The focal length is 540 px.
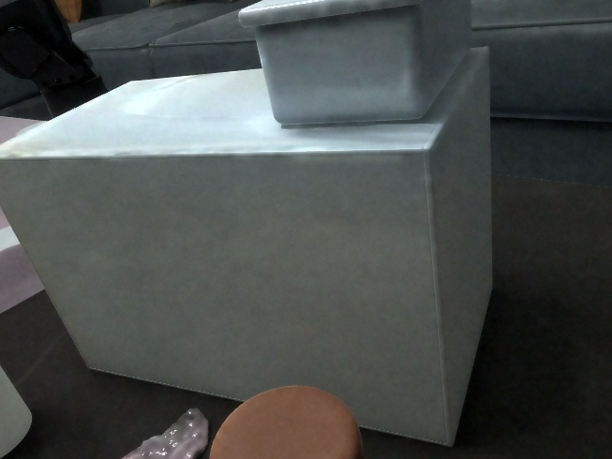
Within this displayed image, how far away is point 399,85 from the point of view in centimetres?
15.2

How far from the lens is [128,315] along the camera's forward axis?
233 millimetres

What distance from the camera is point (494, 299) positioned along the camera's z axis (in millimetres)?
263

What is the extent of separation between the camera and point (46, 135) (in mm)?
227

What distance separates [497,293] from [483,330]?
1.12 inches

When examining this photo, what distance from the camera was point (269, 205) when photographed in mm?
170

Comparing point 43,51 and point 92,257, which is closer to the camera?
point 92,257

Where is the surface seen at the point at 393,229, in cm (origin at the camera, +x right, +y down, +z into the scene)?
(2.5, 0.0, 15.6)

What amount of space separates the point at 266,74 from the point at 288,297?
7.4 cm

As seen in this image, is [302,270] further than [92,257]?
No

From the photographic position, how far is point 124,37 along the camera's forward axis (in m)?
1.590

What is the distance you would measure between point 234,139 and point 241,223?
27 millimetres

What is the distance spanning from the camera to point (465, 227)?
19.0cm

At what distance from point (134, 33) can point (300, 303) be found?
1.620 metres

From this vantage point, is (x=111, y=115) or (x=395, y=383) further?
(x=111, y=115)

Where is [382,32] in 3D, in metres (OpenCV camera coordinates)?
(0.020, -0.052, 0.146)

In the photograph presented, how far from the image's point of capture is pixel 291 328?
195 mm
